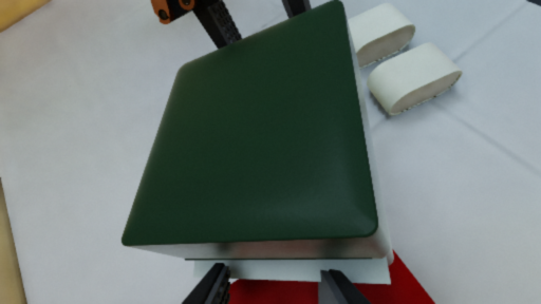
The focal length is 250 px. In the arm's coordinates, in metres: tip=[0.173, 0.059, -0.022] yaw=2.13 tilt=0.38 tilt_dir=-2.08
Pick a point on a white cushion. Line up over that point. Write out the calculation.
White cushion: at (406, 84)
Going straight down, the gripper lands at: (286, 283)
Gap right in the image ~ 0.110 m
Gap up in the image ~ 0.160 m
Image right, in the arm's axes = (cos(yaw), sin(yaw)) = (cos(2.13), sin(2.13)) = (-0.531, 0.848)
Image up, in the arm's axes = (-sin(yaw), cos(yaw)) = (-0.848, -0.531)
Move = gap right * image right + gap up * image up = 0.110 * (-0.531, 0.848) + 0.160 * (-0.848, -0.531) = (-0.194, 0.008) m
Target = tip + move = (0.173, 0.059) + (-0.194, 0.008) = (-0.021, 0.067) m
Distance to move = sqrt((-0.194)**2 + 0.008**2) = 0.194 m
Lined up before moving (within 0.02 m)? 0.194 >= 0.02, so no
